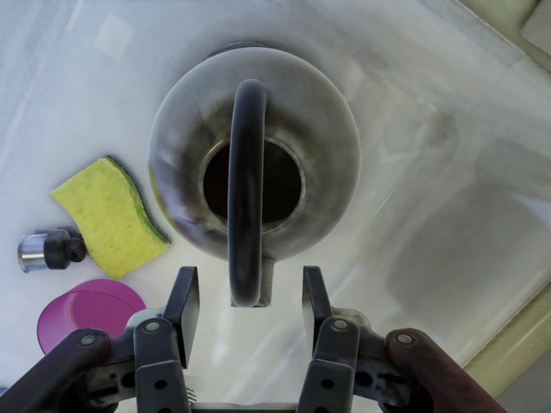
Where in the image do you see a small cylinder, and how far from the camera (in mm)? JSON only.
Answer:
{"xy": [57, 257], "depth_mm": 429}

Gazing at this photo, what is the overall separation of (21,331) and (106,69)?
331 mm

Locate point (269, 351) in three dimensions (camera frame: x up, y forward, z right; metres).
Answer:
(-0.177, 0.520, -0.007)

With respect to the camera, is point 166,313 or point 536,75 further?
point 536,75

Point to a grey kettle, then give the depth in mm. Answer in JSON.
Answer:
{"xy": [282, 140], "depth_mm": 301}

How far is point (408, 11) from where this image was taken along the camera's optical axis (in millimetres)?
273

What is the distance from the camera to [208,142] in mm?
302

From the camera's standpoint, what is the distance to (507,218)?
35.3 centimetres

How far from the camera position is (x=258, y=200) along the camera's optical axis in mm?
212

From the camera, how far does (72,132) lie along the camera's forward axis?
42.1 cm

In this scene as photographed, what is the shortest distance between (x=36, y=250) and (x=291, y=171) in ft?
0.898

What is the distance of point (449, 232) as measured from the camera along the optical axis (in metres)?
0.392

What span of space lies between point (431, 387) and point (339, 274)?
36.9cm

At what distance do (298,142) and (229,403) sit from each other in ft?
0.720

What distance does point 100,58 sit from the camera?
398 mm

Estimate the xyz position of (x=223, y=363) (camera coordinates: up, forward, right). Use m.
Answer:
(-0.196, 0.528, -0.065)

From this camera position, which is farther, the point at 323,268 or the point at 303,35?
the point at 323,268

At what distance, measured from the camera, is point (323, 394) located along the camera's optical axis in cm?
10.3

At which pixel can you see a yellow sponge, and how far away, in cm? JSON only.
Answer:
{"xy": [97, 203], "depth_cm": 42.5}

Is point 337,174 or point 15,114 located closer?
point 337,174
